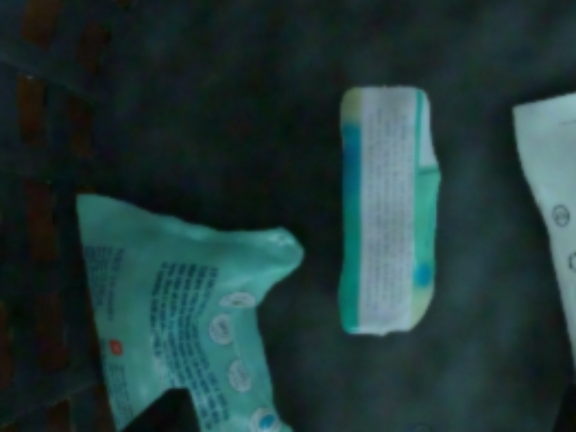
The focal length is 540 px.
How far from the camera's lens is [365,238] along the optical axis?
160 mm

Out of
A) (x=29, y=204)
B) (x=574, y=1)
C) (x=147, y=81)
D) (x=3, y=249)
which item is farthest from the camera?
(x=29, y=204)

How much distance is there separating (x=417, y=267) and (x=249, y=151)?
0.301ft

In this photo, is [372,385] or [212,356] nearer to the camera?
[212,356]

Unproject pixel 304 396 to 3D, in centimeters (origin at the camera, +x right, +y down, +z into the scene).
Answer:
(0.7, 7.3, 21.4)

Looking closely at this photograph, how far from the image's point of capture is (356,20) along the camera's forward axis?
214 millimetres

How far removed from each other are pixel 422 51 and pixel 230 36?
7.4cm

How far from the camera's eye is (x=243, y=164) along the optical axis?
0.222 m

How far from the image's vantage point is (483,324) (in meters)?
0.200

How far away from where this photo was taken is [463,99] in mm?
204

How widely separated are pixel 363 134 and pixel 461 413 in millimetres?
118

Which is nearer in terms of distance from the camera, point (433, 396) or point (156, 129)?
point (433, 396)

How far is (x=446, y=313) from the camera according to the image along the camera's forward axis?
203 millimetres

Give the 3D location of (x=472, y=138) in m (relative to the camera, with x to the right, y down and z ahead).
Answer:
(0.070, -0.029, 0.203)

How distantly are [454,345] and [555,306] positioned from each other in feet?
0.134

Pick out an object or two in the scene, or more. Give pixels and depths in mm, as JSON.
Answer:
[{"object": "mint green packet", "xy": [173, 289], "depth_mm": 168}]

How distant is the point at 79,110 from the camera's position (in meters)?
0.268

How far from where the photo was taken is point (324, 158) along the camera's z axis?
215 millimetres
